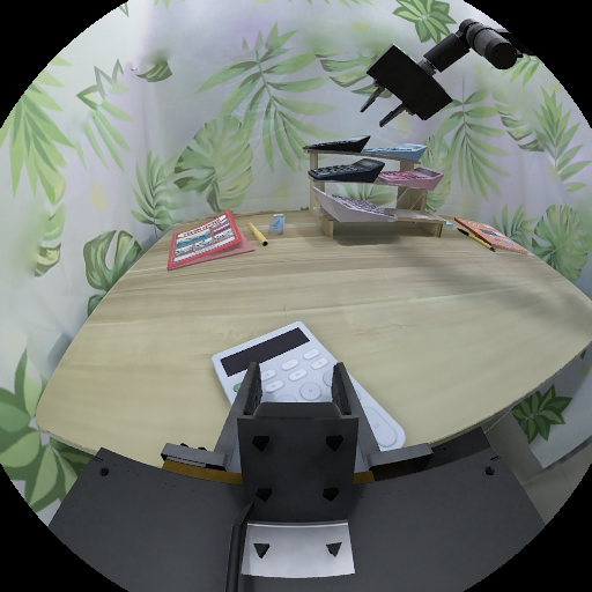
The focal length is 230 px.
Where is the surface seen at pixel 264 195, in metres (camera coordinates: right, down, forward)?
(-0.085, -0.268, 0.584)

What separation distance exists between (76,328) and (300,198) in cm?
58.9

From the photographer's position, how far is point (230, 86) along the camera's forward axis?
0.391 metres

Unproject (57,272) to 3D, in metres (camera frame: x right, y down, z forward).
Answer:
(-0.332, -0.033, 0.203)

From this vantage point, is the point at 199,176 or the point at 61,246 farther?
the point at 199,176

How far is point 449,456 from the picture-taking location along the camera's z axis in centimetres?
40.1

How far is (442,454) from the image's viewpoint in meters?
0.409

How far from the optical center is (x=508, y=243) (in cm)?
44.1

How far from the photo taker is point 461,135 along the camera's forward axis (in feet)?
1.601

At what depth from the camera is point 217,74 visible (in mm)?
360

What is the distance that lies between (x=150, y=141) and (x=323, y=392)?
0.648 metres

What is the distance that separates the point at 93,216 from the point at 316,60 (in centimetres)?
60.9

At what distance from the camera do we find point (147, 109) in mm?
354

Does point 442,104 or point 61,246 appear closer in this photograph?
point 61,246

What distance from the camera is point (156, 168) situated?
472 millimetres

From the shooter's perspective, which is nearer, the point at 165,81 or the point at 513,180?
the point at 165,81

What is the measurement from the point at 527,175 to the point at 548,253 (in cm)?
24.6

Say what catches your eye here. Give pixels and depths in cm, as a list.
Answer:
- light blue calculator (405,150): 42.8 cm
- light purple calculator (335,206): 35.4 cm
- dark blue calculator (370,171): 38.9 cm
- red book (201,248): 39.1 cm
- orange book (504,243): 43.7 cm
- bright pink calculator (427,178): 40.6 cm
